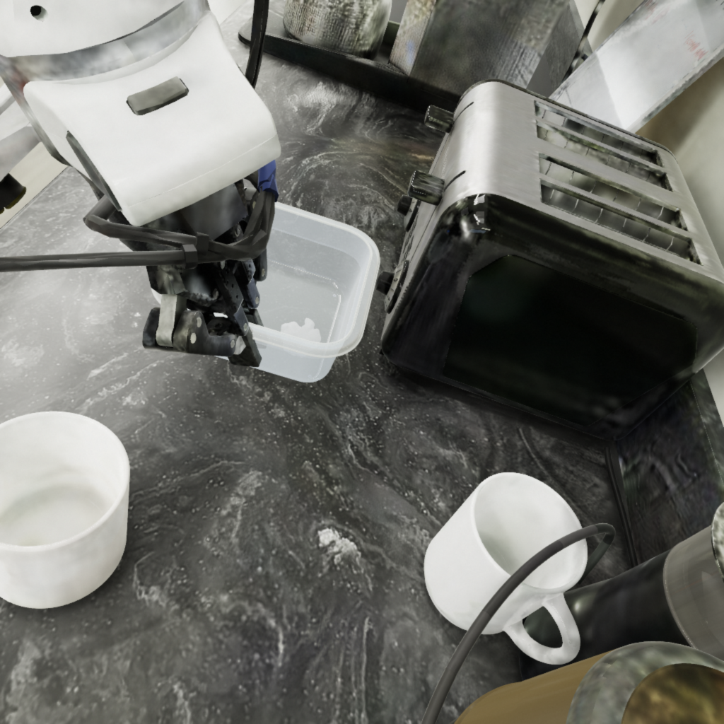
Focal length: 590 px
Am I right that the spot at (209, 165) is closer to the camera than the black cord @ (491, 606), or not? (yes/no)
Yes.
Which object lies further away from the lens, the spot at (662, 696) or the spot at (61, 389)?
The spot at (61, 389).
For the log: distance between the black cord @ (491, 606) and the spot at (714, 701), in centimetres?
About 13.1 cm.
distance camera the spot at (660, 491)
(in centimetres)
About 48.2 cm.
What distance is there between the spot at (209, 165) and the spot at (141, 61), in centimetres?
About 4.8 cm.
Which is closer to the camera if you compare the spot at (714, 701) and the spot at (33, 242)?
The spot at (714, 701).
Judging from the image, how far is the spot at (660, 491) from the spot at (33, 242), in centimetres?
About 57.2 cm.
